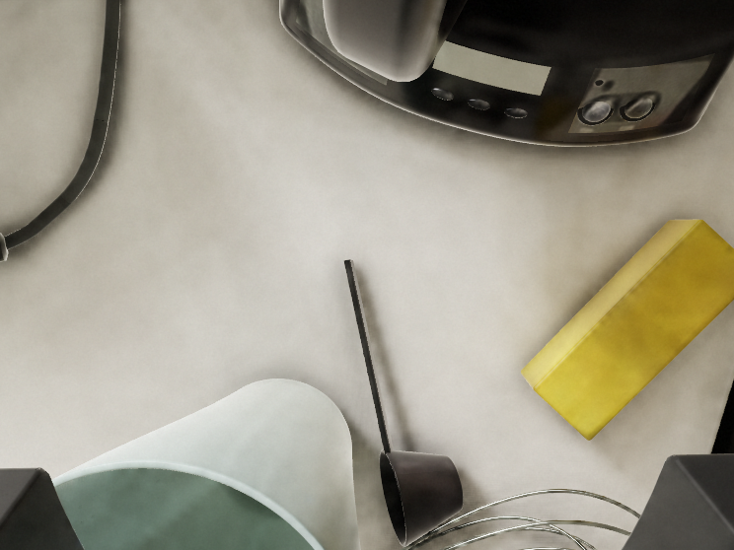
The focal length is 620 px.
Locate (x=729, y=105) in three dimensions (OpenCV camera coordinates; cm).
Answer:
(13.5, -6.3, 23.1)

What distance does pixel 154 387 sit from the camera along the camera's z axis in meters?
0.255

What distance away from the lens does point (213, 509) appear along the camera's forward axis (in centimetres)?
23.7

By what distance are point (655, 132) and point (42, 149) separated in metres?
0.233

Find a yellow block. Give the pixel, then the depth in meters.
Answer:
(606, 370), 0.215 meters

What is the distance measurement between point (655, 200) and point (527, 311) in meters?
0.064

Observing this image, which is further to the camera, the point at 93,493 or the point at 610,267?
the point at 610,267

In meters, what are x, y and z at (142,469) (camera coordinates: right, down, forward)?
(-0.070, 0.060, 0.192)

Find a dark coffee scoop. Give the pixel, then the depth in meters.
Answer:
[408, 495], 0.219 meters

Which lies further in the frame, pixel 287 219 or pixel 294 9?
pixel 287 219

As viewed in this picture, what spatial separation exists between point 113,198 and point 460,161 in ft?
0.454

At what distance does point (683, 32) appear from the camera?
0.612ft

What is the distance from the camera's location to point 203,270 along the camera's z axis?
0.250 meters

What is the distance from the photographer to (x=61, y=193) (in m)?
0.246

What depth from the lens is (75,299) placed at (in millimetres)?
254

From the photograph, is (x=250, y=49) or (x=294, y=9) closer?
(x=294, y=9)

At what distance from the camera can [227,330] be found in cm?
25.1

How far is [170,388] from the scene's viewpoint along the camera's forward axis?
0.255 m

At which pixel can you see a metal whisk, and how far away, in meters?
(468, 541), 0.207 meters

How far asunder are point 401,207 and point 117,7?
0.436 ft
